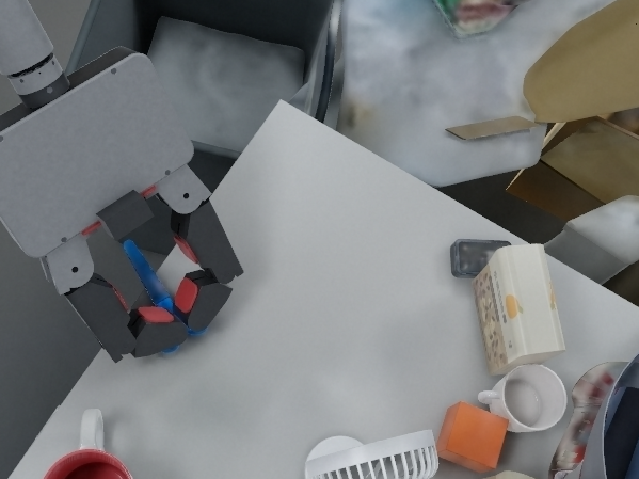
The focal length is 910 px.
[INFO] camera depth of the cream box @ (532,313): 865 mm
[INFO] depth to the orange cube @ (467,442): 889 mm
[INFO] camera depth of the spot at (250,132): 1420 mm
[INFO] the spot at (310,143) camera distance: 1020 mm
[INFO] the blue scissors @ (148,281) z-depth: 936 mm
